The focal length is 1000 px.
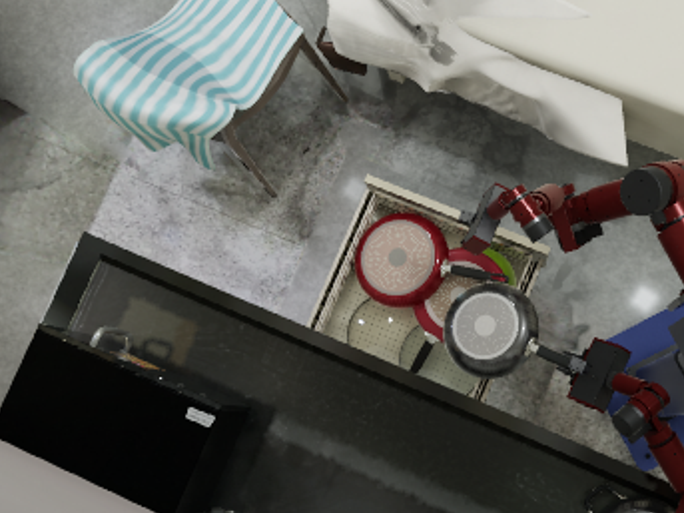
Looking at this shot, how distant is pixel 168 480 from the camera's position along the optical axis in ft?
7.02

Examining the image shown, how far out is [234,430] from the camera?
232.9 centimetres

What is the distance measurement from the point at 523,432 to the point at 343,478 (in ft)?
1.43

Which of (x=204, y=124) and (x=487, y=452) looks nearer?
(x=487, y=452)

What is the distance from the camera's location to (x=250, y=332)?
96.34 inches

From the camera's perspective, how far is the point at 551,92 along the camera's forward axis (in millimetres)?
2672

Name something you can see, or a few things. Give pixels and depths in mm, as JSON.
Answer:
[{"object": "brown chair", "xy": [318, 64], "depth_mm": 3148}, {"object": "red frying pan", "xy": [401, 244], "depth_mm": 2687}, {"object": "striped towel", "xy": [194, 72], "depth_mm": 2858}, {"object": "grey frying pan", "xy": [499, 318], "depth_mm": 2328}]

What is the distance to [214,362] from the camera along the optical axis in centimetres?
244.9

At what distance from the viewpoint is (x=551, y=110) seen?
2689 mm

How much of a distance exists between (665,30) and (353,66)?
0.97m

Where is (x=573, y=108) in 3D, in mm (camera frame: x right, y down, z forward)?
(620, -395, 2664)

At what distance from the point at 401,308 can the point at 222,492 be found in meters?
0.68

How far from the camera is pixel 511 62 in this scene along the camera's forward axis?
2.69m

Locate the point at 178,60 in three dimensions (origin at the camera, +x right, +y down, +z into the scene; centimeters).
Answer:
(-46.0, -55.0, 287.5)

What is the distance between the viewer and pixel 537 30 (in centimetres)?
262.9

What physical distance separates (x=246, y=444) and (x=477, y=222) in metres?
0.77

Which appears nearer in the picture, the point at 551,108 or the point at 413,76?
the point at 551,108

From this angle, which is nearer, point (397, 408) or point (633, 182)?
point (633, 182)
